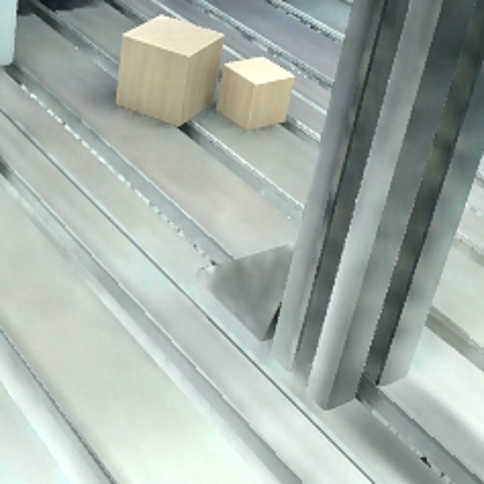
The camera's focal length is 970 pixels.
**Question:** Ignore everything else; how wide is the smallest wooden cube at pixel 258,78, in meters?
**Answer:** 0.026 meters

**Question:** How far does the wooden cube at pixel 170,72 sit from the smallest wooden cube at pixel 258,78, in meters?
**Answer:** 0.033 meters

**Question:** would the wooden cube at pixel 170,72 be more than 0.054 meters across
Write 1 for yes and 0 for no.
**Answer:** 0

